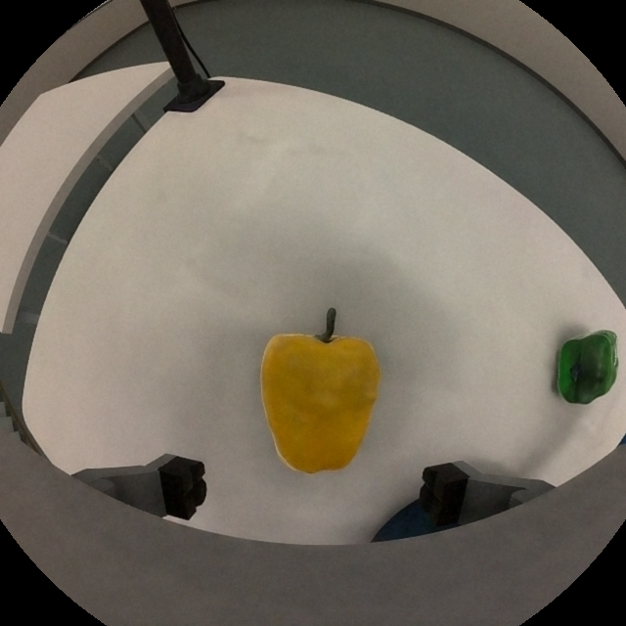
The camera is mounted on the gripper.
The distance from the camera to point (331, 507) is 7 inches.
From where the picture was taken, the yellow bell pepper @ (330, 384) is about 5 inches away.
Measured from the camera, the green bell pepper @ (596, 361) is 5 inches away.
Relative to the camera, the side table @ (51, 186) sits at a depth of 9 inches.
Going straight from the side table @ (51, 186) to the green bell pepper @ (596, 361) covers 30 inches.
